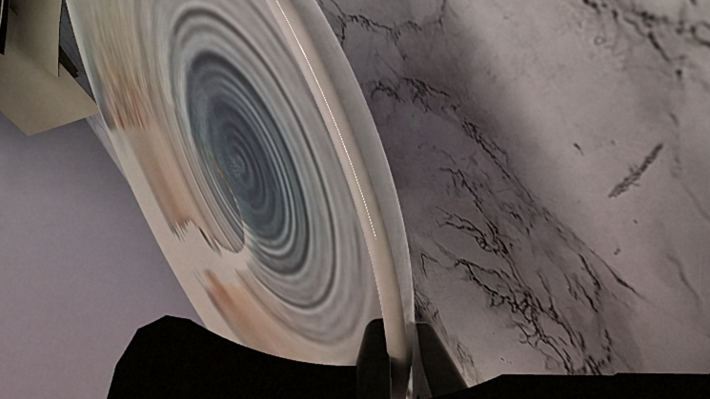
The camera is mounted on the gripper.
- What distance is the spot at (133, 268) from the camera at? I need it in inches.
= 26.4
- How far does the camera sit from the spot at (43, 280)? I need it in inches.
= 24.3
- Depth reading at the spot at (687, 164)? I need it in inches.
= 6.6
